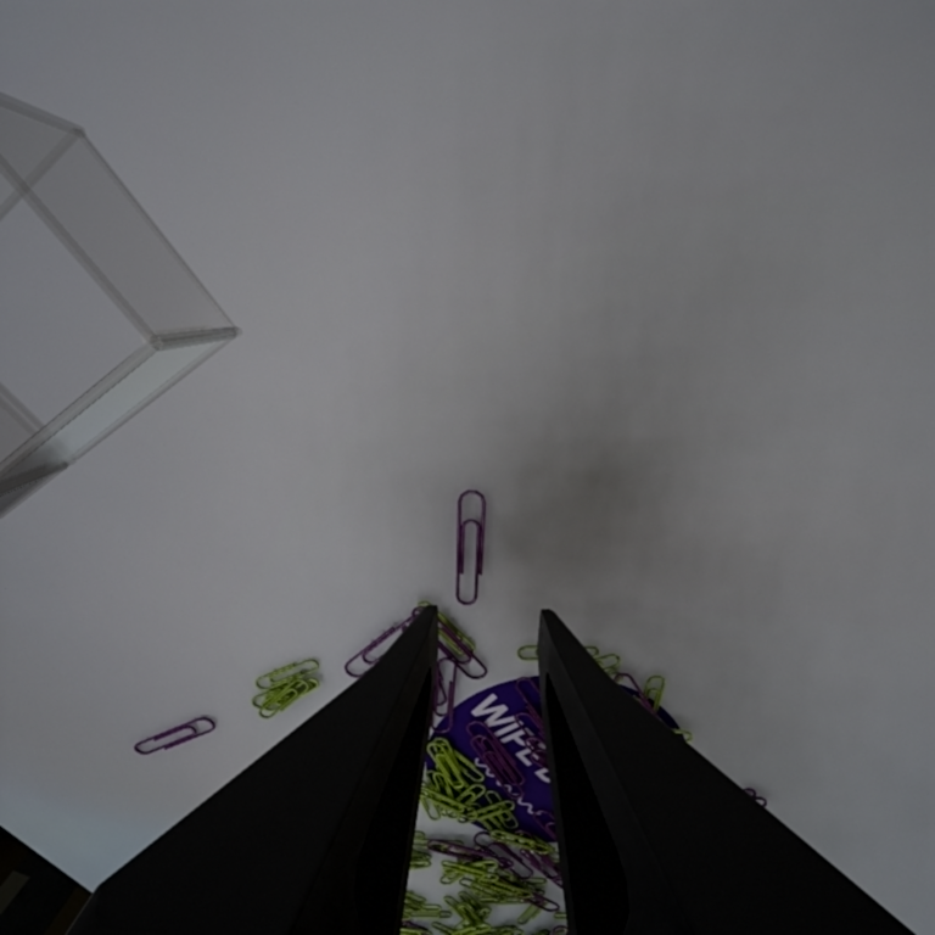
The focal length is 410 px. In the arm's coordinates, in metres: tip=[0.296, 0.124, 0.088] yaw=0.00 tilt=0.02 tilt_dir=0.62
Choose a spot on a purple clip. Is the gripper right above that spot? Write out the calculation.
Purple clip: pixel (479, 555)
Spot straight below the gripper: (487, 537)
Gap right in the picture: about -0.003 m
Gap up in the picture: about -0.006 m
Picture right, in the arm's axes = (cos(yaw), sin(yaw)) = (cos(0.00), sin(0.00)) = (1.000, 0.000)
Picture up, in the arm's axes = (-sin(yaw), cos(yaw)) = (0.000, 1.000)
Move = gap right * picture right + gap up * picture up = -0.003 * (1.000, 0.000) + (-0.006) * (0.000, 1.000) = (-0.003, -0.006) m
New position = tip + move = (0.296, 0.124) + (-0.003, -0.006) = (0.293, 0.118) m
Distance to move = sqrt((-0.003)^2 + (-0.006)^2) = 0.007 m
Lined up (within 0.02 m)? 0.007 < 0.02, so yes
